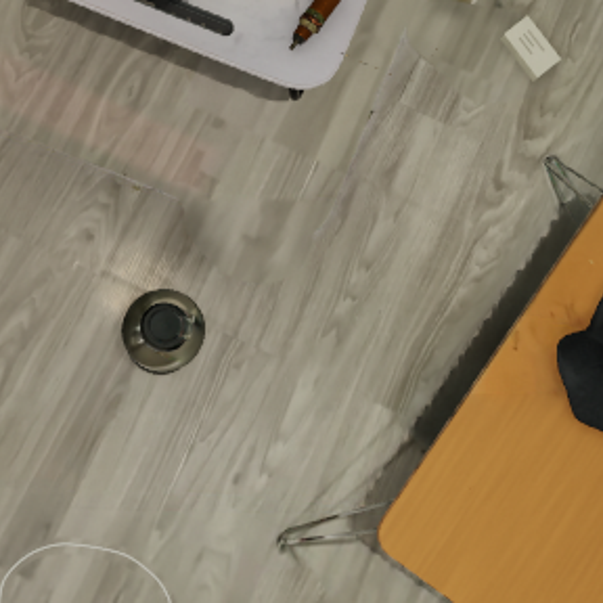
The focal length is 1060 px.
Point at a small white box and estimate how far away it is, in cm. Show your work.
Location: (534, 51)
Opposite edges: (513, 25), (547, 71)
Span in the image = √((547 - 513)² + (71 - 25)²) = 57 px
True span ≈ 9.0 cm
Distance = focal length · true span / span in the image = 1060 · 9.0 / 57 = 167.4 cm
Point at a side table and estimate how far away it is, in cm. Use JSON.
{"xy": [518, 453], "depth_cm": 137.1}
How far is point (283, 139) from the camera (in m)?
1.66
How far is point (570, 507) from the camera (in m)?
1.36
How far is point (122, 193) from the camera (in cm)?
163.4
